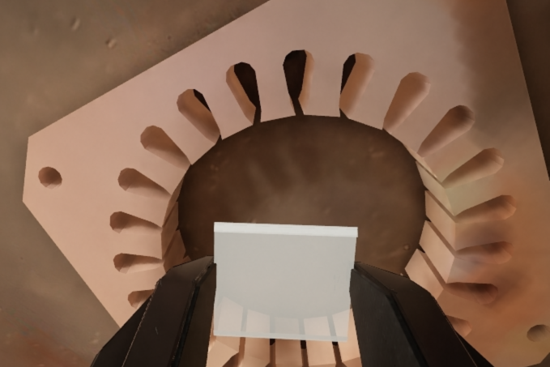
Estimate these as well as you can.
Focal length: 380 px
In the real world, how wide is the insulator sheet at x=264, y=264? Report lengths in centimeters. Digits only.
3.5
